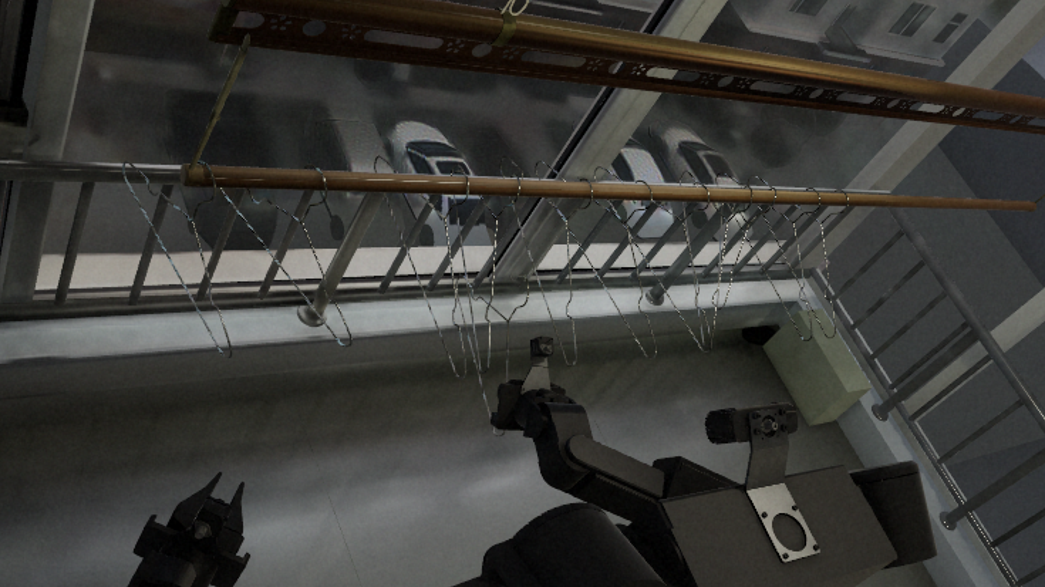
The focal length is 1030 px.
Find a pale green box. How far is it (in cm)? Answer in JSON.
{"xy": [836, 380], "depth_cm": 321.4}
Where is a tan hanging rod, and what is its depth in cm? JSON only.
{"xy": [835, 201], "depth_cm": 196.1}
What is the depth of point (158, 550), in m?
1.020
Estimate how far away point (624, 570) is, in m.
0.827
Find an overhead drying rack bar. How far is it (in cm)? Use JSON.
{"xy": [373, 4], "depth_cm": 105.2}
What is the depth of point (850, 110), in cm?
169.4
